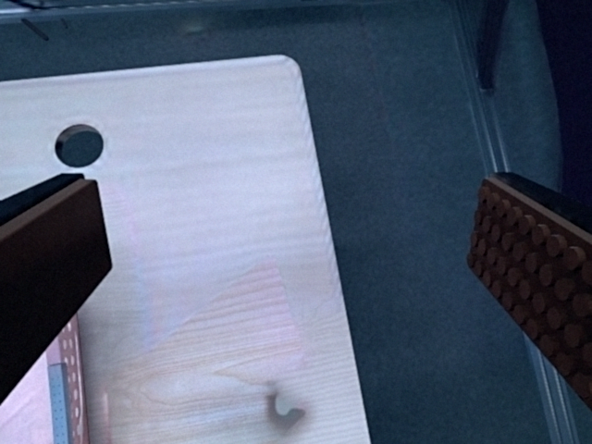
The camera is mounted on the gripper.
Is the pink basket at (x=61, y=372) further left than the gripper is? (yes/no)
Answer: Yes
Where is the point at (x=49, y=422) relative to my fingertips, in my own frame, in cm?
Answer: Left by 21.7 cm / down by 27.5 cm / forward by 19.3 cm
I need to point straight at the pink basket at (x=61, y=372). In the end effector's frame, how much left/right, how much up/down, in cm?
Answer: Left by 17.5 cm / down by 19.3 cm
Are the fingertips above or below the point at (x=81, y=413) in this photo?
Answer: Above
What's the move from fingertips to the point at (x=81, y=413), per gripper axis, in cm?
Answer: Left by 18.8 cm / down by 26.7 cm / forward by 19.4 cm
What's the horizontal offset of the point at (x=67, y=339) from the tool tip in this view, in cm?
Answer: Left by 19.9 cm
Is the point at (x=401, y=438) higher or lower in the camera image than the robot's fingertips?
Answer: Lower
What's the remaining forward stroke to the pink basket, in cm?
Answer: 16.4 cm
